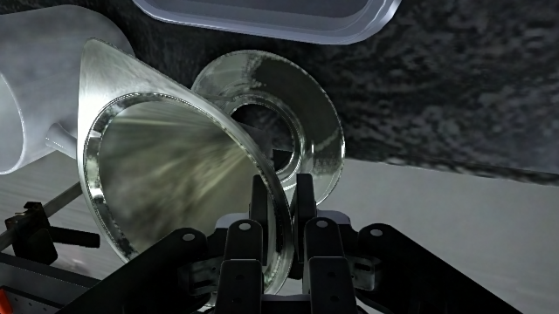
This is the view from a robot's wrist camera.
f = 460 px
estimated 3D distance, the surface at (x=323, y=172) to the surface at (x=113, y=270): 1.95 meters
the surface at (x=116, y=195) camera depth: 0.22 meters
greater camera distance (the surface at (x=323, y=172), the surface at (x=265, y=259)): the surface at (x=323, y=172)
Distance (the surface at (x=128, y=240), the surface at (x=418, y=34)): 0.17 meters
